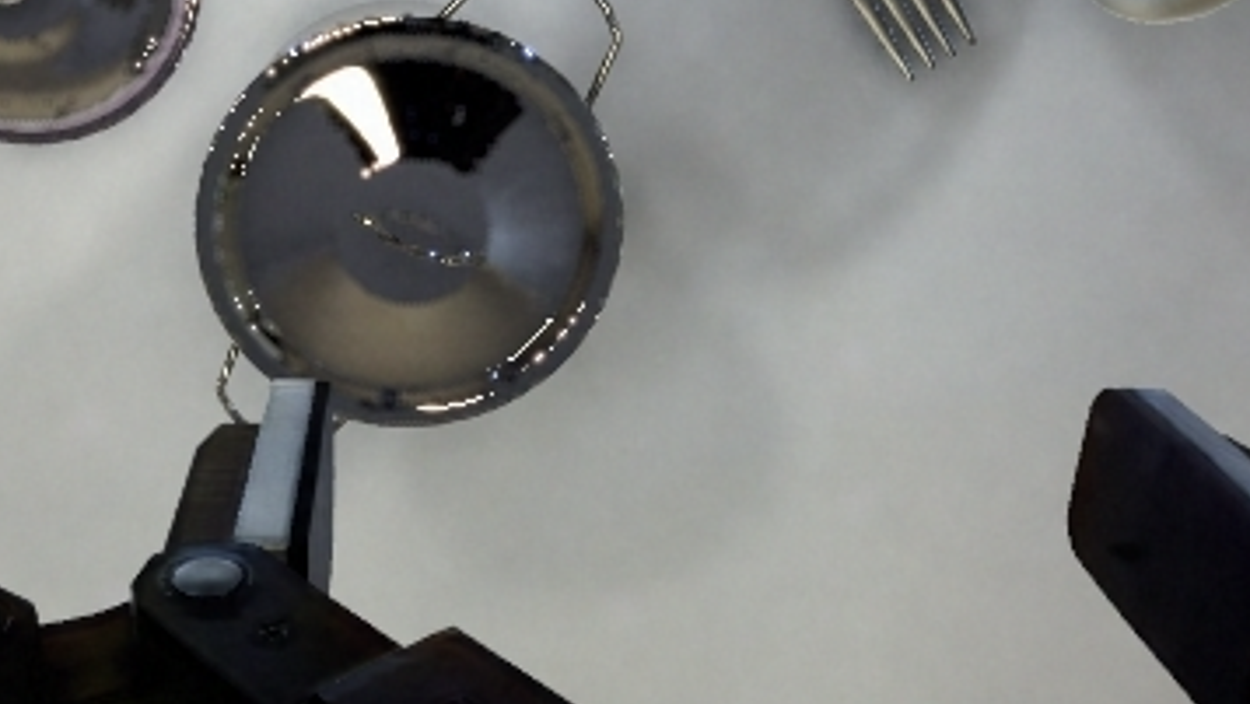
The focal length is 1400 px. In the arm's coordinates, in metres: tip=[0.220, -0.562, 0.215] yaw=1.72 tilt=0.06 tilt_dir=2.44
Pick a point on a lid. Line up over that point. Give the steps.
Lid: at (397, 229)
Spot straight below the gripper: (530, 123)
Error right in the image ~ -0.030 m
Error up in the image ~ -0.025 m
Image right, in the arm's axes = (cos(yaw), sin(yaw)) = (cos(1.72), sin(1.72)) = (-0.149, 0.989)
Image up, in the arm's axes = (-sin(yaw), cos(yaw)) = (-0.989, -0.149)
Move = error right * image right + error up * image up = -0.030 * (-0.149, 0.989) + (-0.025) * (-0.989, -0.149) = (0.029, -0.026) m
New position = tip + move = (0.220, -0.562) + (0.029, -0.026) = (0.249, -0.588) m
Length of the move = sqrt(0.029**2 + (-0.026)**2) = 0.039 m
Lined up already (within 0.02 m)? 0.039 >= 0.02, so no
